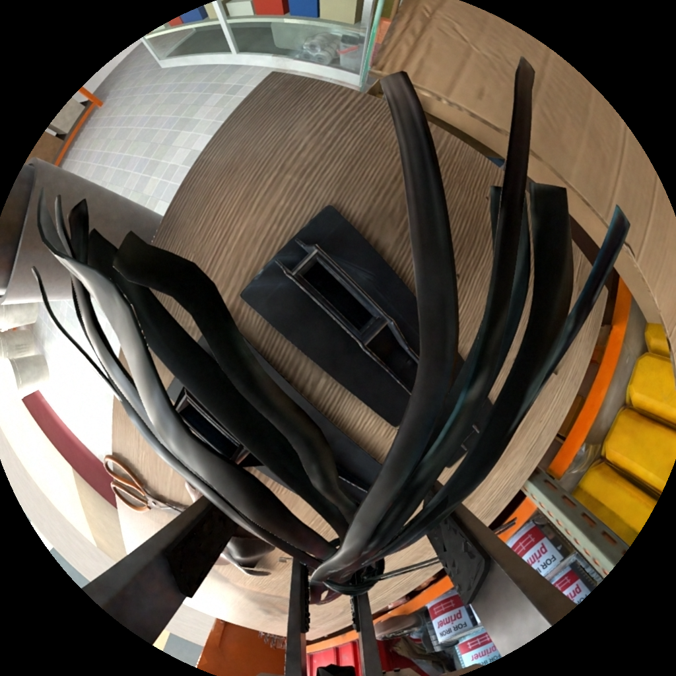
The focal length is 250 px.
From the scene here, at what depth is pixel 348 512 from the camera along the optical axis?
60 millimetres

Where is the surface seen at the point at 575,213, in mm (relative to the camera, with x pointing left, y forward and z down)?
(-327, 195, -171)

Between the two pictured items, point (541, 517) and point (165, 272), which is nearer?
point (165, 272)

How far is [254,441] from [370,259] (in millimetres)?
189

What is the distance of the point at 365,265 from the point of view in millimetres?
213

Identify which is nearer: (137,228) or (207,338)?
(207,338)

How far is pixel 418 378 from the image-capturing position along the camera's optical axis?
0.094ft

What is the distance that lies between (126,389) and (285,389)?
0.190 m

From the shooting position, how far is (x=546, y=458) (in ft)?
1.056

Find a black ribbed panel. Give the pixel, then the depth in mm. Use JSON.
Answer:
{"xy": [371, 333], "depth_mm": 158}

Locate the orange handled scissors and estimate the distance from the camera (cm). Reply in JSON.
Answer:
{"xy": [167, 506], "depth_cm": 24.1}

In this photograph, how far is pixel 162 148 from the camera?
80.9cm

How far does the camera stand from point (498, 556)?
3.5 centimetres

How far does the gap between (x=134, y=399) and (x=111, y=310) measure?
19 mm

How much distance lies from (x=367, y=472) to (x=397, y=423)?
0.216ft

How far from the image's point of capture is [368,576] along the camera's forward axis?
0.073 meters

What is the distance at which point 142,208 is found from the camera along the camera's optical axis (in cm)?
25.2

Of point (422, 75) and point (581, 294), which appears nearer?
point (581, 294)

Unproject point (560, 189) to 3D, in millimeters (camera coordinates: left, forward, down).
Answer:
(-45, 29, -30)
